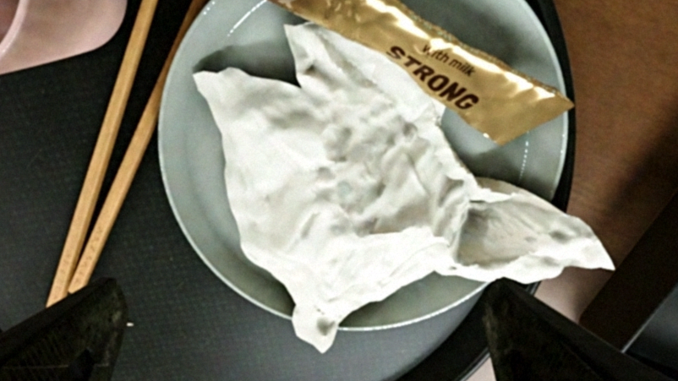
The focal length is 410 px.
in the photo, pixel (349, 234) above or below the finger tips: above
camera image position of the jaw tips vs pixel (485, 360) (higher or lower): higher
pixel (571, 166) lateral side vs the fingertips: right
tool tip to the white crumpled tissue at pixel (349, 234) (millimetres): 72
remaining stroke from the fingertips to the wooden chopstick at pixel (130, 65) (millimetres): 122
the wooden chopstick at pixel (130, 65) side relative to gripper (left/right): left
